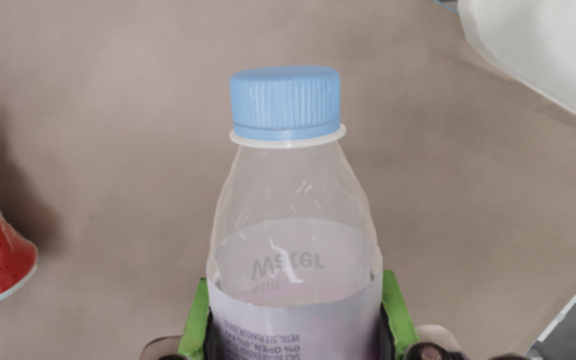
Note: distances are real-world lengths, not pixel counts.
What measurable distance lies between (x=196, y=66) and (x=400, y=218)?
0.147 m

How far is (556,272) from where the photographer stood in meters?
0.280

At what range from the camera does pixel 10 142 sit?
238 mm

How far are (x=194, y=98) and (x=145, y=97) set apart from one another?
1.04 inches

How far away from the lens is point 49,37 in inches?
8.64

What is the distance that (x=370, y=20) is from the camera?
0.726 feet

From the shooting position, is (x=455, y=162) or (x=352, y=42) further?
(x=455, y=162)

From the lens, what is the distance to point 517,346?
0.987 feet

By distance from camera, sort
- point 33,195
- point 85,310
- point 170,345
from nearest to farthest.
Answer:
point 170,345 < point 33,195 < point 85,310

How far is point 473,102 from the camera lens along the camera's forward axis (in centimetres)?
23.8

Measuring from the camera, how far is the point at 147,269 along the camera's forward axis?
270 millimetres

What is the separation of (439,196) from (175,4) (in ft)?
0.593

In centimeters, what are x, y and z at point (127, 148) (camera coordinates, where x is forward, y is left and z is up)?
(24.1, 9.0, 1.8)

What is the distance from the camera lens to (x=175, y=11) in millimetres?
217

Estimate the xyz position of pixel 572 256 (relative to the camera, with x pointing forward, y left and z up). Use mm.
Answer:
(276, -182, -48)

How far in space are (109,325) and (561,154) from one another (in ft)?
0.980
